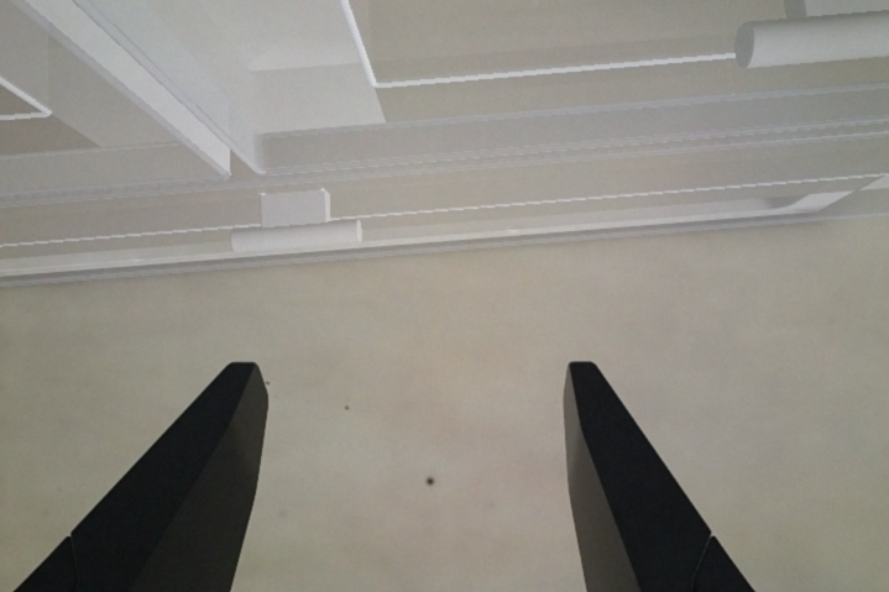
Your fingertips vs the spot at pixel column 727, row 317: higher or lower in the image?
Lower.
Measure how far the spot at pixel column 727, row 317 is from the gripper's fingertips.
18.2 cm.
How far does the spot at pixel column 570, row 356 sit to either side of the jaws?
Right: 4.6 cm.
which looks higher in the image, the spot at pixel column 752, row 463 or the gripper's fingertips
The gripper's fingertips.
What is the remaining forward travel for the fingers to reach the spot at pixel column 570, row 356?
9.9 cm.
